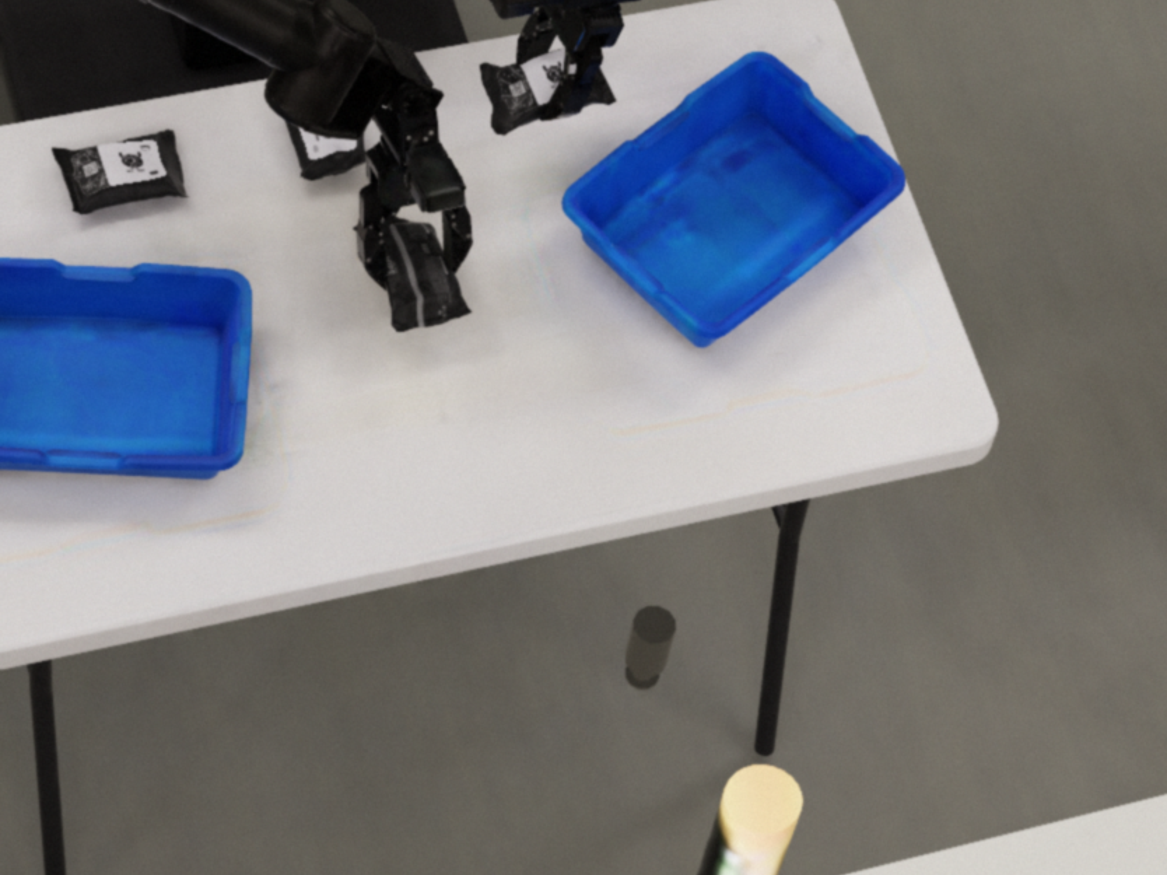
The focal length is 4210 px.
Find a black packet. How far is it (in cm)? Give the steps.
Pixel: (427, 298)
Endpoints: (384, 277), (449, 265)
Size in pixels = √((449 − 384)² + (277 − 265)²) = 66 px
Physical size ≈ 7.2 cm
Distance from the camera = focal length × physical size ÷ size in pixels = 4210 × 7.2 ÷ 66 = 459.3 cm
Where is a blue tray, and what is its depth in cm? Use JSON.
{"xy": [794, 171], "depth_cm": 464.2}
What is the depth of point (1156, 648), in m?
5.250
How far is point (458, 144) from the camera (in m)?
4.606
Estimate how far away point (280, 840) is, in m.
4.959
